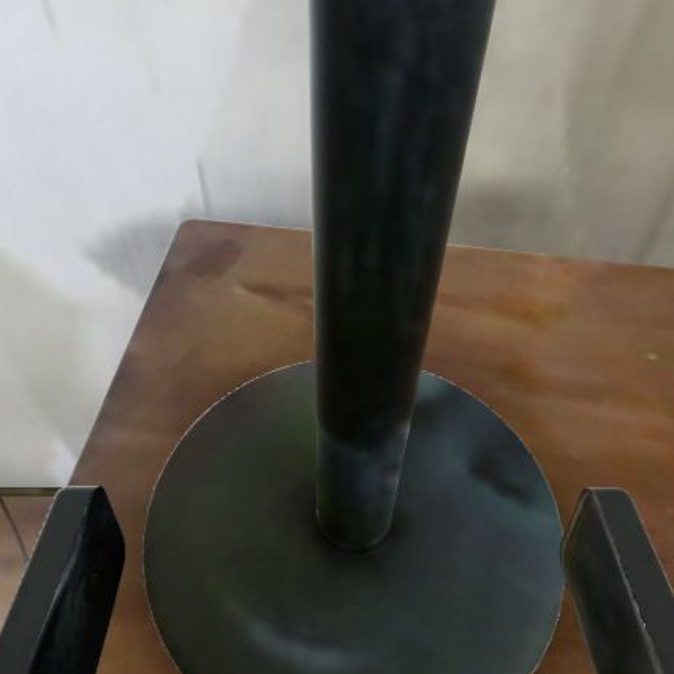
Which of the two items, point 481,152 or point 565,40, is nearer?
point 565,40

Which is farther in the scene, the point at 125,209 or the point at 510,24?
the point at 125,209

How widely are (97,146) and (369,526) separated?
34.6 centimetres

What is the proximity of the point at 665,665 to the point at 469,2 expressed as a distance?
0.09 meters

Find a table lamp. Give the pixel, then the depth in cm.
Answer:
(317, 516), 21.5 cm

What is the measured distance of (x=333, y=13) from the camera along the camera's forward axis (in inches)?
3.28

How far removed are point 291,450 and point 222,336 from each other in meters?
0.10

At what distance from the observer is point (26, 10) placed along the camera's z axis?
365 mm

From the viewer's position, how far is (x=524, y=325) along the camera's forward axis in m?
0.33

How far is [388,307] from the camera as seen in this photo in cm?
11.9

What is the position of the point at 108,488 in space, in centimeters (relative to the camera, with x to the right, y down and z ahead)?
(-9.8, 6.5, 26.4)

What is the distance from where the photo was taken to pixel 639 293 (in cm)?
34.5

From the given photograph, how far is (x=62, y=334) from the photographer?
575 mm

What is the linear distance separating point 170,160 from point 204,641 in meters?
0.34

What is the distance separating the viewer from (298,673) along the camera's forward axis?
0.607ft

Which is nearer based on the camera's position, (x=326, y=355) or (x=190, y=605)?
(x=326, y=355)

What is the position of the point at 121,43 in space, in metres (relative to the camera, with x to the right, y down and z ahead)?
(-0.127, -0.172, 0.379)

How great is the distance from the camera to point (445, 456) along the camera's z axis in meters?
0.24
